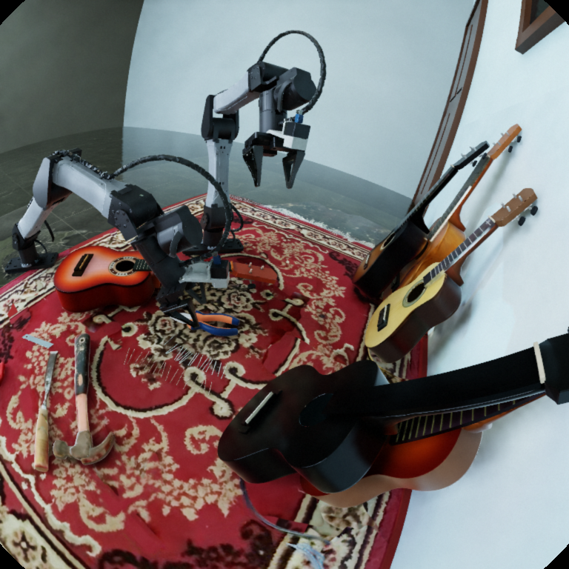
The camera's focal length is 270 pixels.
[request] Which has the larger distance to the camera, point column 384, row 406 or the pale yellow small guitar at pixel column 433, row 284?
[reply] The pale yellow small guitar at pixel column 433, row 284
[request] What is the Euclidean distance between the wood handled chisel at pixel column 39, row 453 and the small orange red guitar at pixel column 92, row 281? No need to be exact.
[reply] 15 inches
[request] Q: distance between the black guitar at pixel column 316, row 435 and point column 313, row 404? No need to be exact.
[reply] 6 inches
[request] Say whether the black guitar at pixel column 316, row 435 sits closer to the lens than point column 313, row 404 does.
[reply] Yes
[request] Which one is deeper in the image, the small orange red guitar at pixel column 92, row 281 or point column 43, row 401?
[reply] The small orange red guitar at pixel column 92, row 281
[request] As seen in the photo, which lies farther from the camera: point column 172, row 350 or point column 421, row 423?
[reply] Point column 172, row 350
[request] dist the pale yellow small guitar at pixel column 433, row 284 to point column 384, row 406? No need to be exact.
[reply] 15 inches
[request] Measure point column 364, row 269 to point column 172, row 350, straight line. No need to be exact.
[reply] 22 inches
